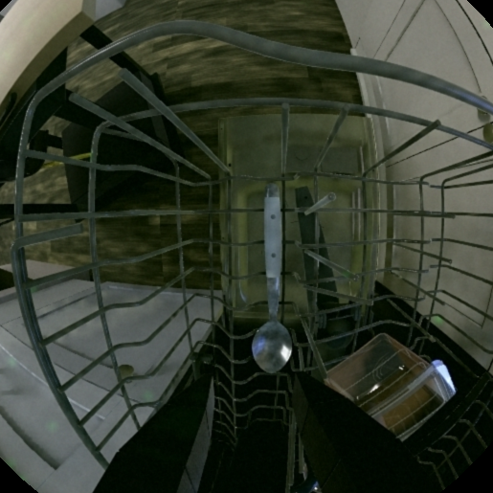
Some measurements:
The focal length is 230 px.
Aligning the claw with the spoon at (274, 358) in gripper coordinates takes 3.1 centimetres to the right and 7.8 centimetres down.
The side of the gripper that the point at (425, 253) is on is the right.
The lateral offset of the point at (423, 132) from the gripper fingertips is 9.8 centimetres to the right.
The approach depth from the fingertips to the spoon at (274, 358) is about 13.5 centimetres.
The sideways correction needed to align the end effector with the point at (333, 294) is 6.0 centimetres to the right.
